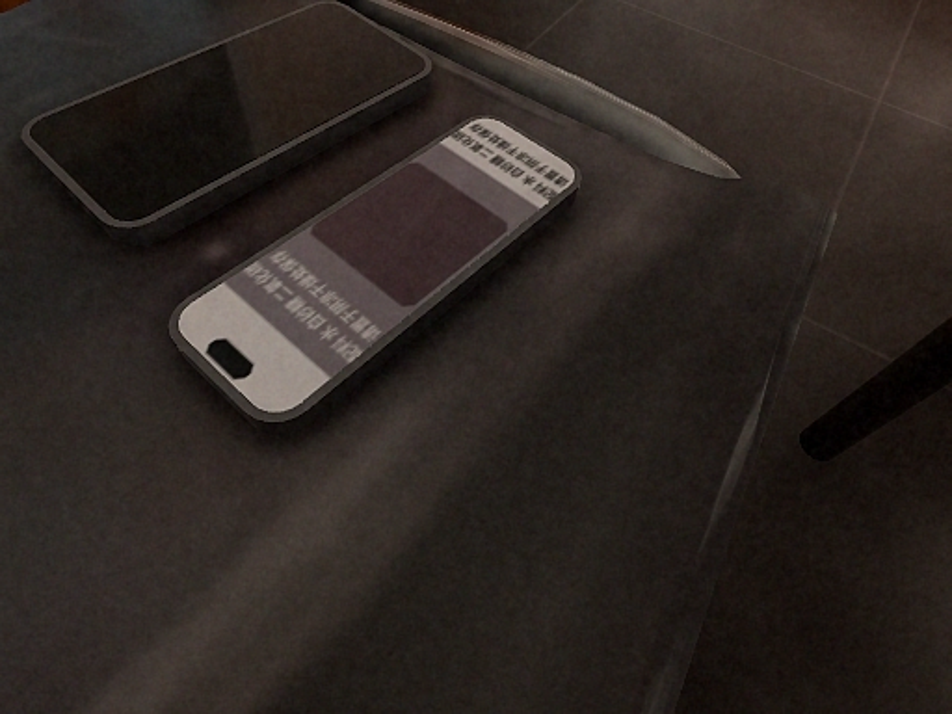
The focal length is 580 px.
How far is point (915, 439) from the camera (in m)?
0.700
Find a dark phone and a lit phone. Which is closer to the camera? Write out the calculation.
Dark phone: pixel (138, 183), depth ≈ 20.6 cm
Lit phone: pixel (315, 311), depth ≈ 18.3 cm
Compare the depths: 18.3 < 20.6
Closer to the camera: lit phone
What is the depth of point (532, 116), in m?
0.261
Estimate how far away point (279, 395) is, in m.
0.166
